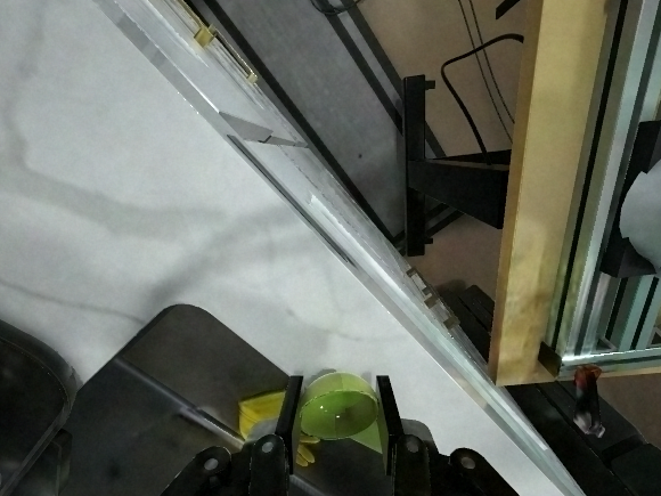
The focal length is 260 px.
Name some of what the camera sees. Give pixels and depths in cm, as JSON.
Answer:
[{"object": "green scoop", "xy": [355, 408], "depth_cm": 14.7}]

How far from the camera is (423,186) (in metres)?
0.756

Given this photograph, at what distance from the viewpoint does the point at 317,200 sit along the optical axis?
12.92 inches

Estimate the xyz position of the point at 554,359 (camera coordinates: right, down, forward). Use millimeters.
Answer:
(329, 164, 375)

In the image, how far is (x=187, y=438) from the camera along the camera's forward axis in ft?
1.573

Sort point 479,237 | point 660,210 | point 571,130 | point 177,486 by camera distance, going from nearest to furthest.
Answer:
point 177,486, point 660,210, point 571,130, point 479,237

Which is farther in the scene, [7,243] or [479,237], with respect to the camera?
[479,237]

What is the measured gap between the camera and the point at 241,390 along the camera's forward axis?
50.5 cm

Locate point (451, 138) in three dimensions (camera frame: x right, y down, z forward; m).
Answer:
(0.469, -0.422, 1.000)

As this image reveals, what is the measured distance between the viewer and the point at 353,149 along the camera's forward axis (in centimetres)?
100.8

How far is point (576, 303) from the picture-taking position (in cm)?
33.4

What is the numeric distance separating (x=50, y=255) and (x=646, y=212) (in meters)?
0.494

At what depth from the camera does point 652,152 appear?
0.253 m

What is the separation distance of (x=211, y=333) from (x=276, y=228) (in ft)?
1.289

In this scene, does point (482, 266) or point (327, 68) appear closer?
point (327, 68)

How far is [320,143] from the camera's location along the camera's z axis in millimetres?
1000

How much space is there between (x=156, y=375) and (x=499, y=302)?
60.6 cm

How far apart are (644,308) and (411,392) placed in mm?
399
